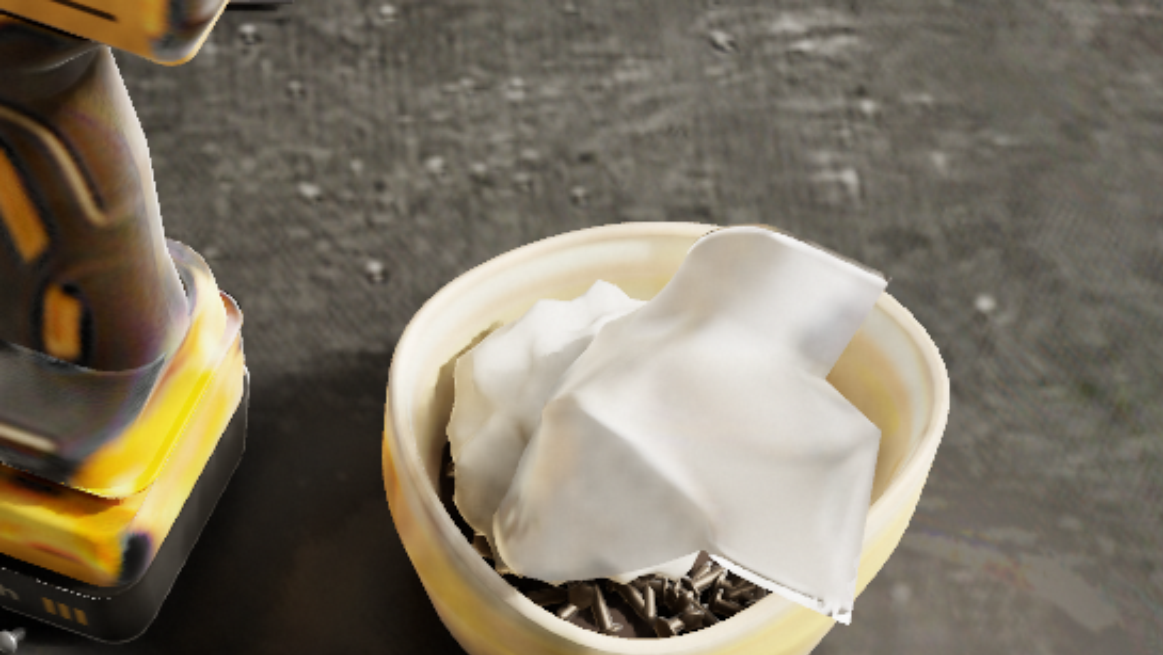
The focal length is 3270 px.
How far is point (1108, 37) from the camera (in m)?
0.846
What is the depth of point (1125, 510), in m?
0.753
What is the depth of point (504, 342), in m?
0.690
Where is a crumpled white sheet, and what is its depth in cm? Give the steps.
Pixel: (728, 357)
Endpoints: (645, 573), (687, 252)
Size in the image = √((687 − 645)² + (573 − 252)²) = 324 px
Physical size ≈ 6.3 cm
Depth = focal length × physical size ÷ size in the image = 3270 × 6.3 ÷ 324 = 63.6 cm
